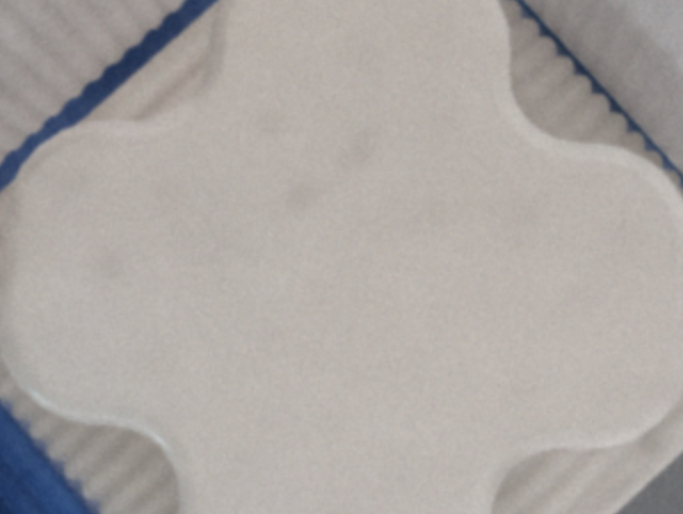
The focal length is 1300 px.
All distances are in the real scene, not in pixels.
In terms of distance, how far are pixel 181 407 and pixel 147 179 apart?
0.146 ft

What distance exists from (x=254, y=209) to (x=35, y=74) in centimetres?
6.5

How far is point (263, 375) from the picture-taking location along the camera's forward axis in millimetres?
247

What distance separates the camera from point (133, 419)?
0.248m

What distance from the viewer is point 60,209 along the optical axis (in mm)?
253

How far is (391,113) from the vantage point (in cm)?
25.2

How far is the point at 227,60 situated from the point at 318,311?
0.052m

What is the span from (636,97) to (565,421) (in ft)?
0.277

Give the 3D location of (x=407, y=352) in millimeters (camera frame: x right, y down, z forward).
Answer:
(13, 18, 246)

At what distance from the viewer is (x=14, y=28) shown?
25.6 cm

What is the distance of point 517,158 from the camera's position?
24.9 centimetres

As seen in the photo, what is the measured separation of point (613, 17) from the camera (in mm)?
264

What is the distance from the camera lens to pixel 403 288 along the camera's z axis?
24.8cm

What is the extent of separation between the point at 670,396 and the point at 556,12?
3.77 inches

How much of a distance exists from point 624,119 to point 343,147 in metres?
0.082

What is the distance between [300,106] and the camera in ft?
0.830

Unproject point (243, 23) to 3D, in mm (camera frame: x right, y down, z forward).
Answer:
(-19, -45, 256)

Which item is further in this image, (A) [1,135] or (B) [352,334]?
(A) [1,135]

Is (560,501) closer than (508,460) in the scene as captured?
No

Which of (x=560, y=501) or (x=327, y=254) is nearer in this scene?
(x=327, y=254)

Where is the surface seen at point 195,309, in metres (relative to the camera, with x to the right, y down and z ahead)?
(-0.028, 0.010, 0.249)
